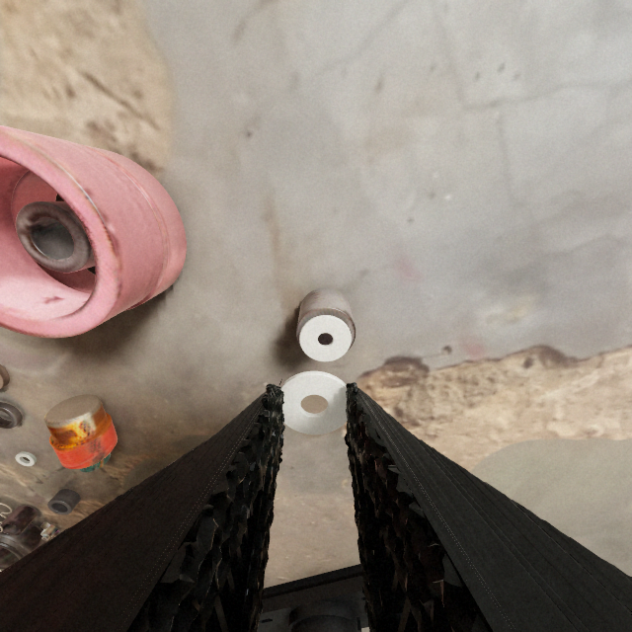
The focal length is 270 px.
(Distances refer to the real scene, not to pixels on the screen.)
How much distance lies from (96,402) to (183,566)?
18.8 cm

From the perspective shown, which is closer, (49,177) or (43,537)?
(49,177)

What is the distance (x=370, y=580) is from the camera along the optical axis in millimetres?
55

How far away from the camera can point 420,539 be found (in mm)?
32

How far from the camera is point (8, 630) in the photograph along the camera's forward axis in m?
0.021

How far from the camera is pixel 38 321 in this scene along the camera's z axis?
0.324ft

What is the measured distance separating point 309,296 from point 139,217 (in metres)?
0.078

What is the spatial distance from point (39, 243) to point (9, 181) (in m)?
0.023

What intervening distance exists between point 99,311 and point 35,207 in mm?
50

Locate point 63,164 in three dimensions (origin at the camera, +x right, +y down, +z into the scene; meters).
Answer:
(-0.075, -0.045, 0.079)

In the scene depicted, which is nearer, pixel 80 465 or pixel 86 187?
pixel 86 187

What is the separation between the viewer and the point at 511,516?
1.25 inches

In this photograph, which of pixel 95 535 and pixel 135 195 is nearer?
pixel 95 535

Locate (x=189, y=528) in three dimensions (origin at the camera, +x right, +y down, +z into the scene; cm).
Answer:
(-1.4, 2.4, 3.0)

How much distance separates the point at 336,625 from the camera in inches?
9.23

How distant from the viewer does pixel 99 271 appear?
0.298 feet

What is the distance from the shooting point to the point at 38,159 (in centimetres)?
7.8
